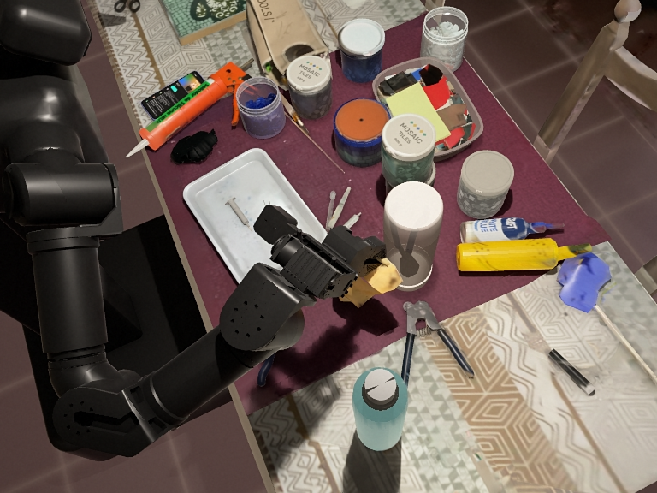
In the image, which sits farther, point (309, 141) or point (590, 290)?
point (309, 141)

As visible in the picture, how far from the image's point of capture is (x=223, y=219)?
129.8 cm

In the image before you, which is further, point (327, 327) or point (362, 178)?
point (362, 178)

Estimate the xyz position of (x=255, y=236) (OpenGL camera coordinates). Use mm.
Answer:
(-158, 21, -1272)

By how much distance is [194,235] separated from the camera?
1.290 meters

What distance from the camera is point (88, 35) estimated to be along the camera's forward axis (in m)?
0.828

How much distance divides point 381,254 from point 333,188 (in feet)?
1.217

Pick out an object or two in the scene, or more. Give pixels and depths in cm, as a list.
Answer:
- yellow bottle (490, 259): 115.4 cm
- lidded jar (472, 203): 120.5 cm
- wooden chair (546, 142): 137.0 cm
- black rag (198, 142): 136.8 cm

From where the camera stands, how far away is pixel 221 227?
4.230ft

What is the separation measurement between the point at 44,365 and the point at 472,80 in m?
1.375

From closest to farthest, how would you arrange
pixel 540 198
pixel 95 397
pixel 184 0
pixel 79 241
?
pixel 95 397
pixel 79 241
pixel 540 198
pixel 184 0

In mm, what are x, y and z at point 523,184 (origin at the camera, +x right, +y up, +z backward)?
(429, 136, -1288)

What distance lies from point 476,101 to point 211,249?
711 mm

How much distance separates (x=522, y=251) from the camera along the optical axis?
115.0cm

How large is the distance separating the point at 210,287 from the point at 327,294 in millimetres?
524

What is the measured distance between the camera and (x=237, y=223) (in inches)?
50.79

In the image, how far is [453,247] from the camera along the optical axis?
4.042 ft

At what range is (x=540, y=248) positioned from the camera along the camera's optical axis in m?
1.148
